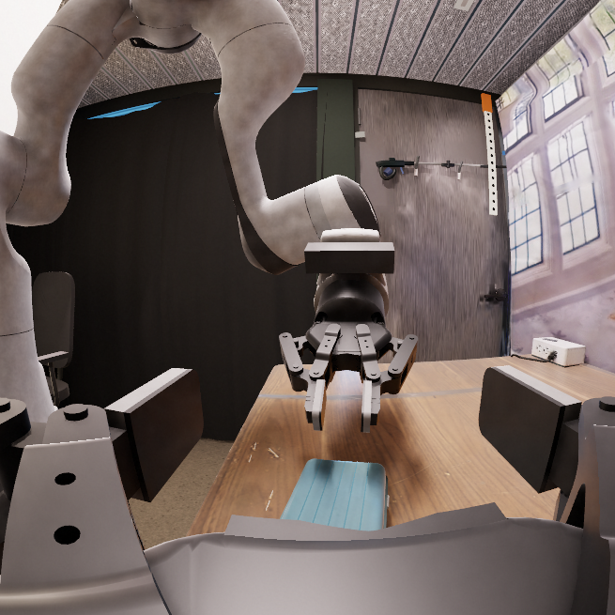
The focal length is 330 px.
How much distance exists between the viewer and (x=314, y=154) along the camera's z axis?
1.82m

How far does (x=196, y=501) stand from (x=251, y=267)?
131.9 centimetres

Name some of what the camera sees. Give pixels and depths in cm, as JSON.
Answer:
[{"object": "white power strip box", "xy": [559, 350], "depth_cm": 60.0}]

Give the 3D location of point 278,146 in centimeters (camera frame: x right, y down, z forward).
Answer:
(-18.4, -95.3, 179.3)

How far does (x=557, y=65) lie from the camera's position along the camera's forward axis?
0.52 meters

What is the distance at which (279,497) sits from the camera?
275mm

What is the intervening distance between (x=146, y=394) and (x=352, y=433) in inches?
15.11

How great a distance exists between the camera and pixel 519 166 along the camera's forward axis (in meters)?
0.80

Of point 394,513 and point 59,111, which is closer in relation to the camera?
point 394,513

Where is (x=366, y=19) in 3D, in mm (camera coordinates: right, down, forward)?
(284, -1496, 1222)

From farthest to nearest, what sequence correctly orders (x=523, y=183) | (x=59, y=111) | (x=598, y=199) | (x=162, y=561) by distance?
(x=523, y=183) > (x=598, y=199) > (x=59, y=111) > (x=162, y=561)

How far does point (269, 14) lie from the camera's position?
0.28 m

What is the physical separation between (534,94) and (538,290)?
59.5 centimetres

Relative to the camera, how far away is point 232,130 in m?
0.36

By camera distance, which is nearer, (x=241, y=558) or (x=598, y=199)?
(x=241, y=558)

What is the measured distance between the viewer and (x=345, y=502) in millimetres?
202

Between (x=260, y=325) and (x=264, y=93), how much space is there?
1.64 metres

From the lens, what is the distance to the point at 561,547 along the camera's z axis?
0.02 m
